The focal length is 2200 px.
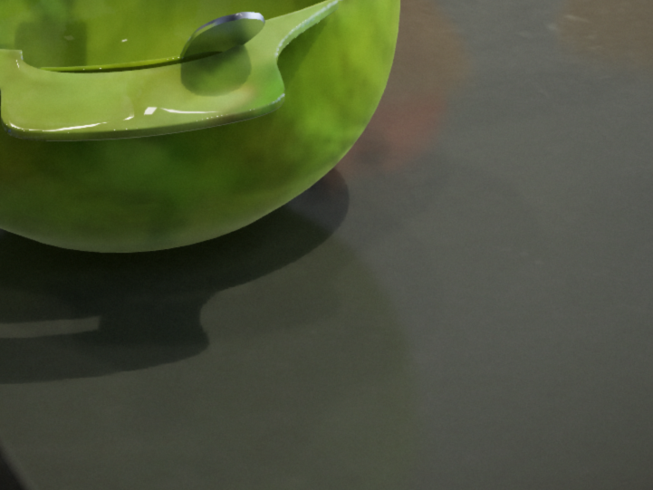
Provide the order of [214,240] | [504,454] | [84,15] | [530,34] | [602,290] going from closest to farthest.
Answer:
[504,454]
[602,290]
[214,240]
[84,15]
[530,34]

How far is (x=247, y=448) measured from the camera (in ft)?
1.97

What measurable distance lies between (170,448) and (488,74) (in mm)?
327

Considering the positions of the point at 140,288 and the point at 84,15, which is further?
the point at 84,15

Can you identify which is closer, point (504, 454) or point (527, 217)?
point (504, 454)

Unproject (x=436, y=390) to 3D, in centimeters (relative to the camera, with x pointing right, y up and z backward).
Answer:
(3.1, -4.1, -62.5)

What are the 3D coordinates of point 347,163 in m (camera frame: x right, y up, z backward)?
(0.008, 0.030, -0.799)

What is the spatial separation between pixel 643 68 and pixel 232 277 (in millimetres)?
247

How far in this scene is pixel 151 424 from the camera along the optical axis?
2.019ft

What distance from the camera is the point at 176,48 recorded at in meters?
0.82

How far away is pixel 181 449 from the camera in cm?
60.0

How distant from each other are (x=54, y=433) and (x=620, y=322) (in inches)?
6.82

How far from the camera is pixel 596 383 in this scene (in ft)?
2.05

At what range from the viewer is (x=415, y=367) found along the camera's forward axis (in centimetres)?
64.0

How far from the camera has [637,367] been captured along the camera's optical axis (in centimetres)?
63.2

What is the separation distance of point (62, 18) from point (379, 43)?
0.539ft

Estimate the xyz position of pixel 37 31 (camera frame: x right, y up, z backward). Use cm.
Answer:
(-10.7, 7.9, -81.4)

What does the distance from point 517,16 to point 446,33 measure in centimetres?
3.7

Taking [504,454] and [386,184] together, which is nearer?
[504,454]

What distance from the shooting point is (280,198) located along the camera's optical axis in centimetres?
70.6

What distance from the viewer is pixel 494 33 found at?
36.80 inches

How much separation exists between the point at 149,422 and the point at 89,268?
0.381ft

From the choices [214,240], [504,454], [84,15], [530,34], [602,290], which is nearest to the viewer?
[504,454]
